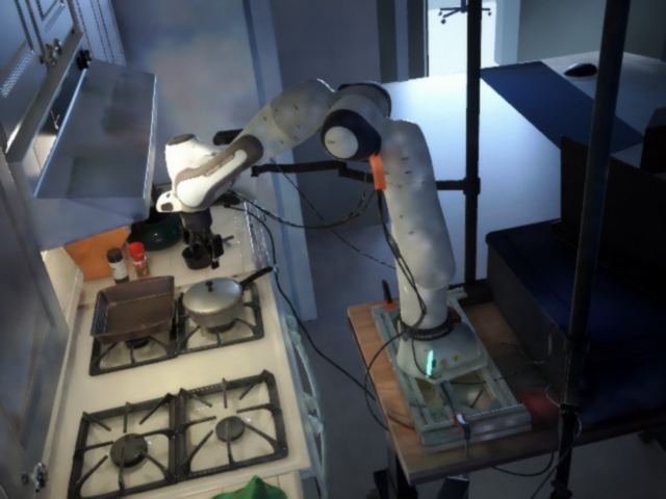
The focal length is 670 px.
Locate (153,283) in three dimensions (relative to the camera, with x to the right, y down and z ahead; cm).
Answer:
(-51.3, 9.7, 190.5)

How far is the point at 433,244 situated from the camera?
138.9cm

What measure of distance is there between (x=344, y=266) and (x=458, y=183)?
1912 mm

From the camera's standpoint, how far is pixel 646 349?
4.610 ft

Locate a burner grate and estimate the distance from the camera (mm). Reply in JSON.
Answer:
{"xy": [254, 306], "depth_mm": 1843}

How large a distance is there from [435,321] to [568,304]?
1.015ft

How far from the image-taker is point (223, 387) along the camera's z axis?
1563 mm

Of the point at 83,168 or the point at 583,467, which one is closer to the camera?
the point at 83,168

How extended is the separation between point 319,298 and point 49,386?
2.513 meters

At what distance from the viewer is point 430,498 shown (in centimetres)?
235.5

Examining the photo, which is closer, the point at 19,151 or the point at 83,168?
the point at 19,151

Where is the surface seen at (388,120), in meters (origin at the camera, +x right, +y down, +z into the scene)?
(0.112, -0.262, 1.346)

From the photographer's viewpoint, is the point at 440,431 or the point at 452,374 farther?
the point at 452,374

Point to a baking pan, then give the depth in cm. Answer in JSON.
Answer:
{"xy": [139, 303], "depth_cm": 189.7}

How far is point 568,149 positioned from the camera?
1.655 m

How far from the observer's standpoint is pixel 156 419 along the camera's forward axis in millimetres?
1584

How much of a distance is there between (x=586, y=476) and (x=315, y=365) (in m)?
1.193

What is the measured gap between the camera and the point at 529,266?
1.696 m

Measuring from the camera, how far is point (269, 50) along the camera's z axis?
2.437m
